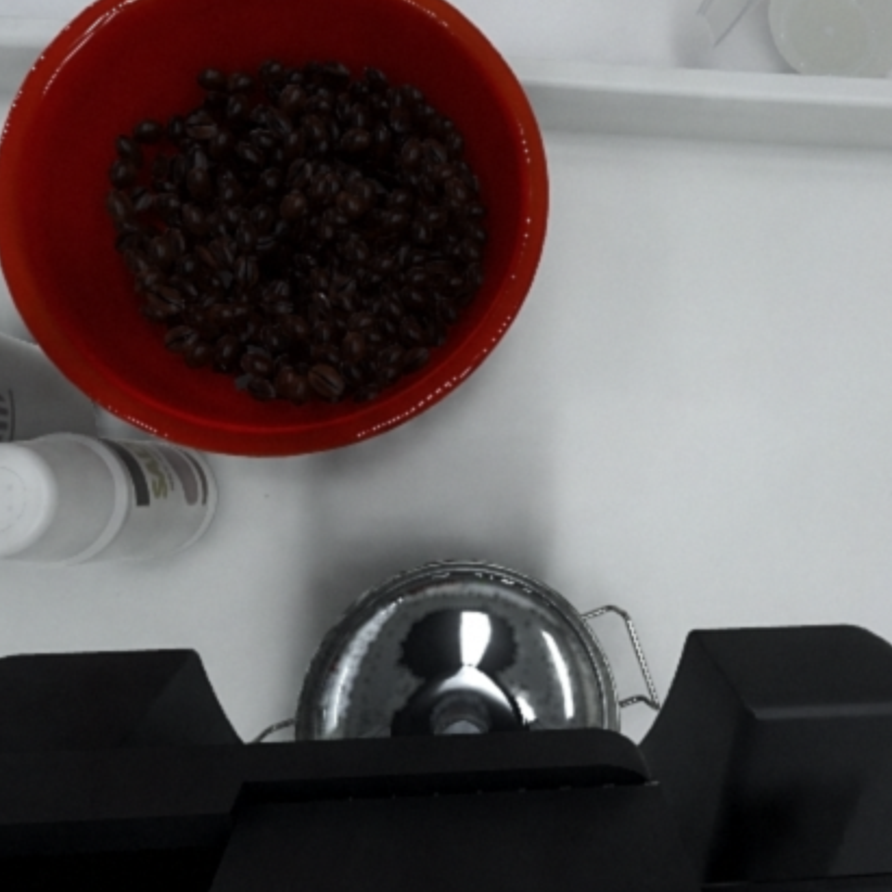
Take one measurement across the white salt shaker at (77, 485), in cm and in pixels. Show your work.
Real size ≈ 3.7 cm
Opposite edges: (77, 434), (77, 563)
Size in the image = 563 - 434 = 129 px
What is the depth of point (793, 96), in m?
0.20
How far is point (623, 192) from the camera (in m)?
0.22
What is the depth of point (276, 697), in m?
0.19
